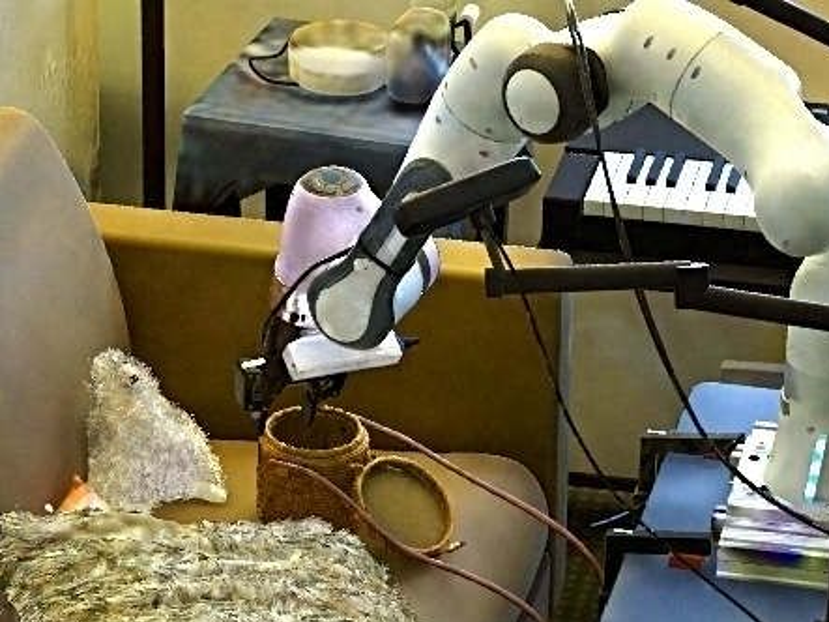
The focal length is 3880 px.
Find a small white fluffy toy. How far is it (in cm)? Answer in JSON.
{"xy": [133, 446], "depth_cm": 461.5}
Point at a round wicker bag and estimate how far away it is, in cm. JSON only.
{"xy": [309, 474], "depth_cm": 444.4}
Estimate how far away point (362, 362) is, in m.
4.33
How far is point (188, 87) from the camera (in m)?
5.55
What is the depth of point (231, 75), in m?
5.22
